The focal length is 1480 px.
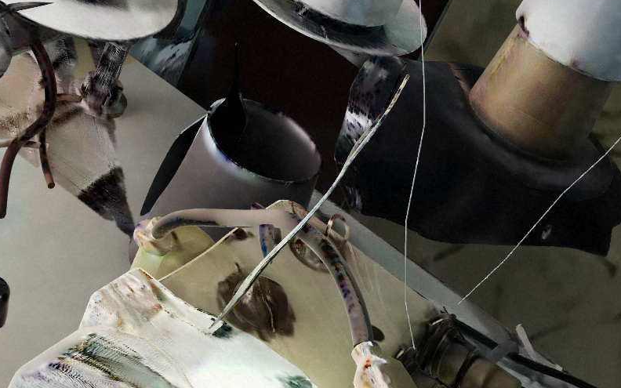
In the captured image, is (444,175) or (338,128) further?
(338,128)

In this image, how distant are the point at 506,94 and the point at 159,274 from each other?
0.915 ft

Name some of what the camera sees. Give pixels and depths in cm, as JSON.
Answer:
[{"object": "tan cardboard tube", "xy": [539, 110], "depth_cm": 78.9}, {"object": "black cable", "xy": [532, 364], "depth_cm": 89.0}]

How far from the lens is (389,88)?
31.46 inches

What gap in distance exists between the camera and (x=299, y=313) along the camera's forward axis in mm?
580

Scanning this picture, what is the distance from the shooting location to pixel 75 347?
0.50 m

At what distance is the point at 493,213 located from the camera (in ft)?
2.54

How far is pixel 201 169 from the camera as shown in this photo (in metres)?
0.79

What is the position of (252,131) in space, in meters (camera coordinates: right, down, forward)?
(-0.033, -0.035, 0.836)

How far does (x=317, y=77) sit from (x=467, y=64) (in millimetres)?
351

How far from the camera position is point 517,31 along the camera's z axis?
0.80 meters

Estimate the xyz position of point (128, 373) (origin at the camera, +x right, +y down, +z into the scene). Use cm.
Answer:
(-6.0, 5.9, 48.7)

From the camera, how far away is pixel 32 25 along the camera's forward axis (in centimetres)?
77.4

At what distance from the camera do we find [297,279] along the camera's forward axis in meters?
0.60

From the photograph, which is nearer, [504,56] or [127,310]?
[127,310]

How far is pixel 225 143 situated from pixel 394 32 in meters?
0.12

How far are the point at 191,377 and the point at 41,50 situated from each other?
0.34 metres

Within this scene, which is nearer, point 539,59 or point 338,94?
point 539,59
